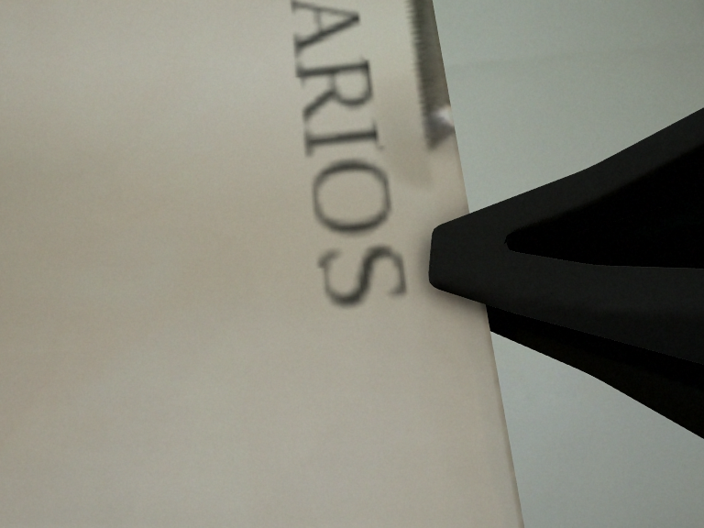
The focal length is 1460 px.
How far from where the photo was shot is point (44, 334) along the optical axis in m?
0.278

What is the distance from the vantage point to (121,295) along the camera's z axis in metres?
0.284

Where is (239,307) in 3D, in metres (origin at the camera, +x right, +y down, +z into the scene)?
(-0.022, 0.008, 0.281)

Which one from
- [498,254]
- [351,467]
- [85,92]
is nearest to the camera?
[351,467]

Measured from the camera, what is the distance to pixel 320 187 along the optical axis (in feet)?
0.992

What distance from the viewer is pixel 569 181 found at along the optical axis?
0.287 metres

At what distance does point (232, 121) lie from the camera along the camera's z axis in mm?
318

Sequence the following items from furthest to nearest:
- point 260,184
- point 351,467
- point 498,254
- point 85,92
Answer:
point 85,92 → point 260,184 → point 498,254 → point 351,467

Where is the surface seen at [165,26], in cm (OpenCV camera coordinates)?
(-4.4, -5.6, 34.1)

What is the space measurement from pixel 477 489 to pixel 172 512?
0.052 metres

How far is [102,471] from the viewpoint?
0.836 ft

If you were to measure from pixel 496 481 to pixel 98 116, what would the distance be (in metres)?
0.128

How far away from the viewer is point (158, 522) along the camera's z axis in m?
0.247

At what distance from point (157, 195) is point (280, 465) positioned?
75mm

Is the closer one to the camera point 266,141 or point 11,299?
point 11,299

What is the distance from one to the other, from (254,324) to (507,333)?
5.0cm

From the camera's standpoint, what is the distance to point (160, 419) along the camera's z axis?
10.33 inches

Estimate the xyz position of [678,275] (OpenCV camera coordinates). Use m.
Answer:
(0.058, 0.002, 0.259)

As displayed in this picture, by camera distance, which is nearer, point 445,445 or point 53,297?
point 445,445

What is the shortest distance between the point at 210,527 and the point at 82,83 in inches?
4.88

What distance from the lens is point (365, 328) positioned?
0.275 m

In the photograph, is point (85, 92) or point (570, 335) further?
point (85, 92)

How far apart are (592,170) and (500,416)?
5.7 centimetres
